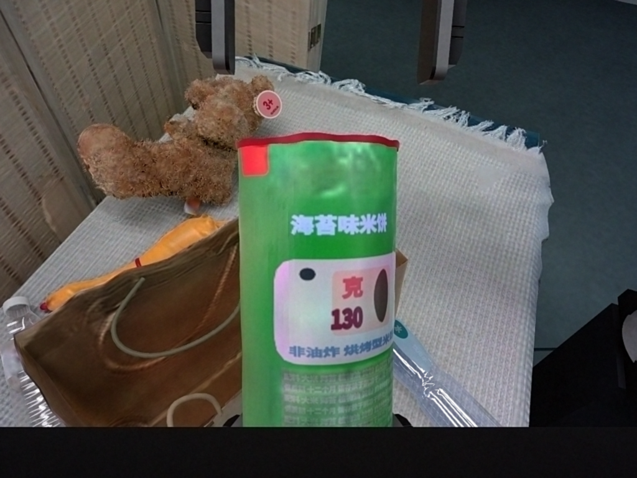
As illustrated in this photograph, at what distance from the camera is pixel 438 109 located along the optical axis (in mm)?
959

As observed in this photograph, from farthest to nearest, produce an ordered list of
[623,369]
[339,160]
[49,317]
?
[623,369] → [49,317] → [339,160]

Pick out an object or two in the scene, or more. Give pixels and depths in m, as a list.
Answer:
- green can [297, 218]: 0.145 m
- brown plush toy [212, 137]: 0.663 m

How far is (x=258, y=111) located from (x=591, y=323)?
0.672 metres

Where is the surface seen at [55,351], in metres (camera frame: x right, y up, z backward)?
(-0.195, -0.083, -0.319)

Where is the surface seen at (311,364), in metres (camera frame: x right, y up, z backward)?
(-0.002, -0.043, -0.149)

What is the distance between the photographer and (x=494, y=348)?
24.02 inches

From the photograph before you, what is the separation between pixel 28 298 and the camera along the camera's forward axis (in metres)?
0.612

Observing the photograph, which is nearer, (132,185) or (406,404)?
(406,404)

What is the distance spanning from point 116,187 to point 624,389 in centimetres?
75.3

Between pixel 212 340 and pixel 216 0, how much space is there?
1.120 feet

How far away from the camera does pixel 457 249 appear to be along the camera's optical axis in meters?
0.715

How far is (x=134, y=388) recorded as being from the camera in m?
0.398

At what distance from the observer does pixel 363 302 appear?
15.2 cm

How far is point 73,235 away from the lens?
2.245ft

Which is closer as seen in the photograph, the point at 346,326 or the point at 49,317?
the point at 346,326

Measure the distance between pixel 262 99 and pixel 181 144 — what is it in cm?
17.1

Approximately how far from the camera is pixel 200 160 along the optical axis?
0.661 metres
